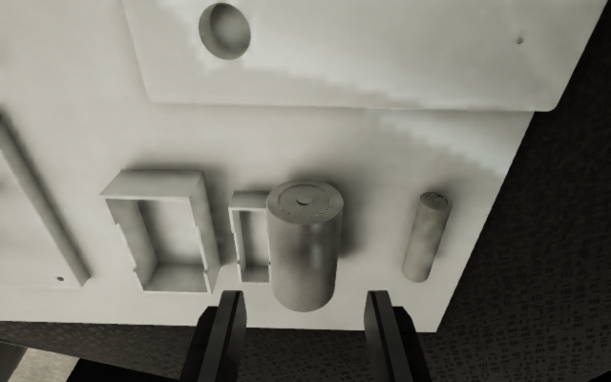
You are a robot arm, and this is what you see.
What's the z-distance of the spot at pixel (x=431, y=83) from the camera? 4.5 inches from the camera.
the large gray cylinder seen at (x=316, y=213) or the spot at pixel (x=55, y=350) nearer to camera Closer: the large gray cylinder seen at (x=316, y=213)
Depth to the thin gray cylinder seen at (x=413, y=266), please. The camera is 6.6 inches from the thin gray cylinder seen at (x=413, y=266).
